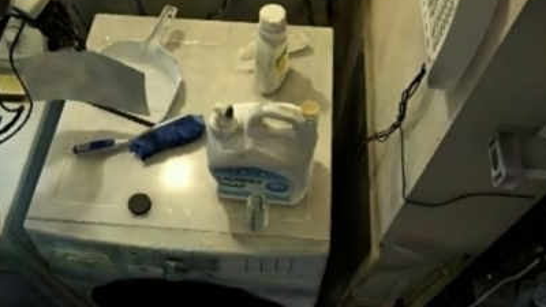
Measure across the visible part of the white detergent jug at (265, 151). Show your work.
Physical size ~ 21.6 cm
Endpoints: (207, 146), (313, 156)
Apparent size = sqrt((313 - 207)**2 + (156 - 146)**2) = 106 px
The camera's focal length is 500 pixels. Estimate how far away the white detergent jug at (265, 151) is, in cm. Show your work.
Depth = focal length * physical size / apparent size = 500 * 21.6 / 106 = 101.9 cm
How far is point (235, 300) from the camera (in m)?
1.255
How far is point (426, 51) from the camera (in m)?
0.721
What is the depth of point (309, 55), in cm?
137.3
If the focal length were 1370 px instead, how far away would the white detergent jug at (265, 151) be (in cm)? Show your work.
Depth = focal length * physical size / apparent size = 1370 * 21.6 / 106 = 279.2 cm
